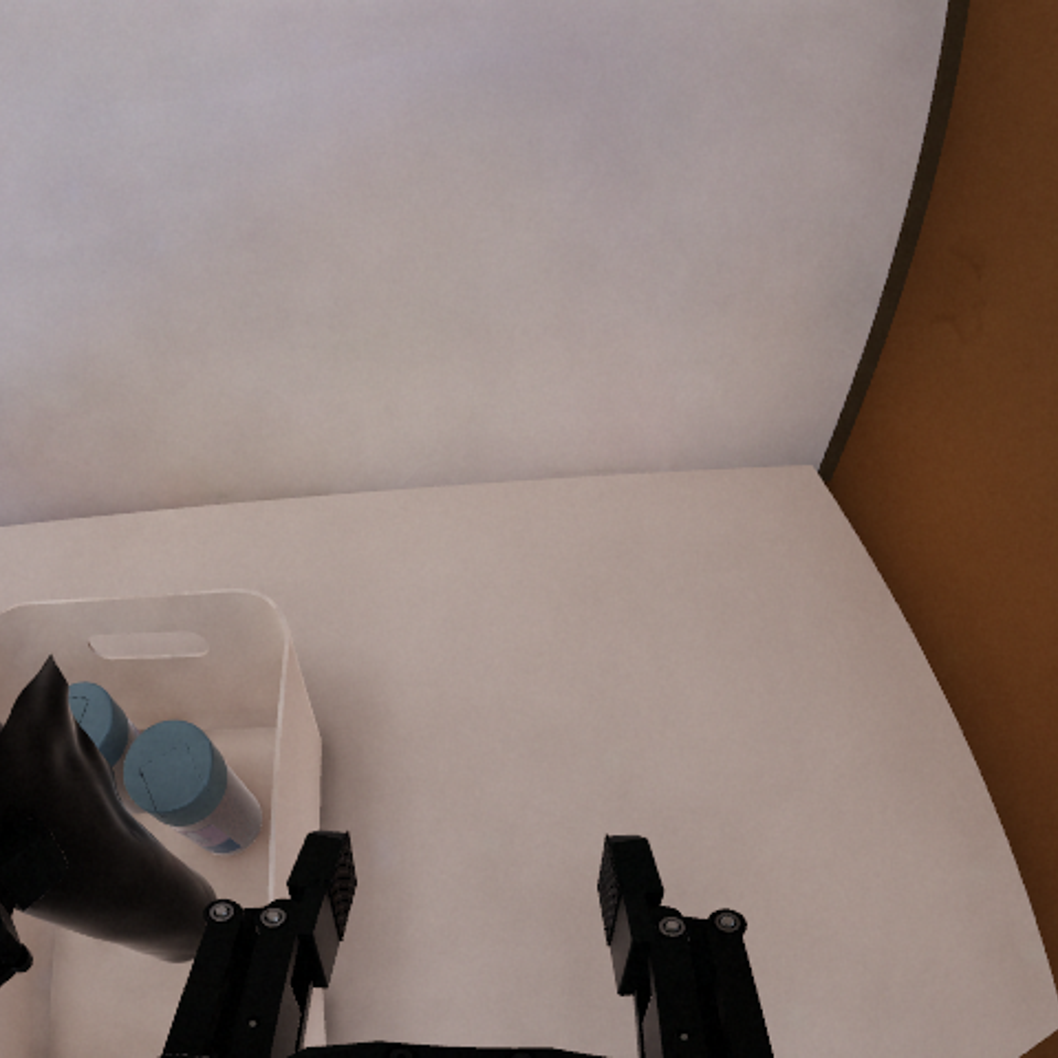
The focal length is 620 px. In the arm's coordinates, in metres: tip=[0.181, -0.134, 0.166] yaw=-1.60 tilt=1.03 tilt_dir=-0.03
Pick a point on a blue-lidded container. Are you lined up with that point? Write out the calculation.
Blue-lidded container: at (232, 812)
Where the gripper would land if it went straight down: (490, 949)
Gap right in the picture ≈ -0.127 m
Gap up in the picture ≈ 0.052 m
Picture right, in the arm's axes = (cos(yaw), sin(yaw)) = (cos(-1.60), sin(-1.60)) = (-0.029, -1.000)
Picture up, in the arm's axes = (-sin(yaw), cos(yaw)) = (1.000, -0.029)
Move = gap right × picture right + gap up × picture up = -0.127 × (-0.029, -1.000) + 0.052 × (1.000, -0.029) = (0.056, 0.125) m
Target = tip + move = (0.181, -0.134) + (0.056, 0.125) = (0.237, -0.009) m
Distance to move = √(0.056² + 0.125²) = 0.137 m
Lined up (within 0.02 m)? 0.137 ≥ 0.02, so no
